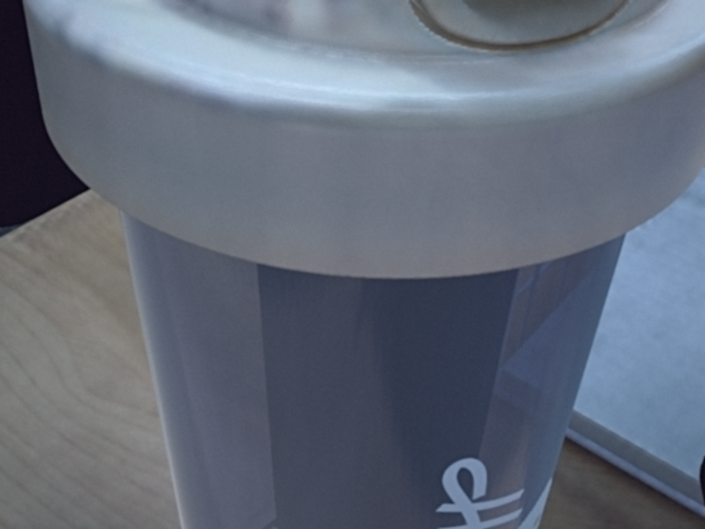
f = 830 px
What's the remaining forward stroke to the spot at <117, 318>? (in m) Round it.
Something like 0.14 m.

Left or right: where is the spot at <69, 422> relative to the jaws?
Should be left.

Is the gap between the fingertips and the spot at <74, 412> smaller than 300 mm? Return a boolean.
true

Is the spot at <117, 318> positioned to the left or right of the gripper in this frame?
Going by the photo, left.

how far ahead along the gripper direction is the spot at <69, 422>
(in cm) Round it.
10 cm forward.

